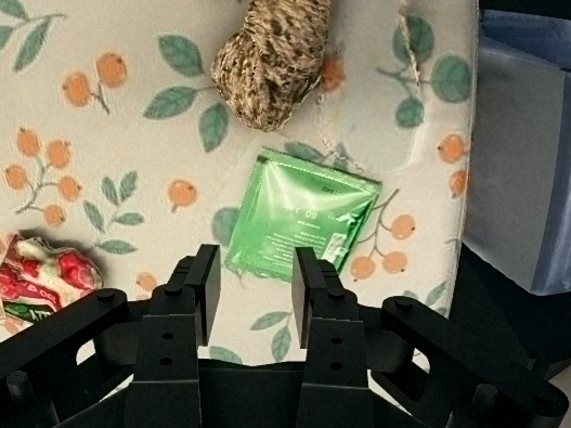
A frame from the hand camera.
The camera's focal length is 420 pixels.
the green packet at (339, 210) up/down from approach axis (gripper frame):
Down 1.6 cm.
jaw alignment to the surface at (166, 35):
Left 5.9 cm / up 10.4 cm.
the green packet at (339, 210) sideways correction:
Right 5.6 cm.
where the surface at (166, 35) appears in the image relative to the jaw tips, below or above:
Above.
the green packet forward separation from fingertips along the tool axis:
14.0 cm.
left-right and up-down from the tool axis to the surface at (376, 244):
Right 9.0 cm / down 4.8 cm.
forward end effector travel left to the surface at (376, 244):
15.5 cm.
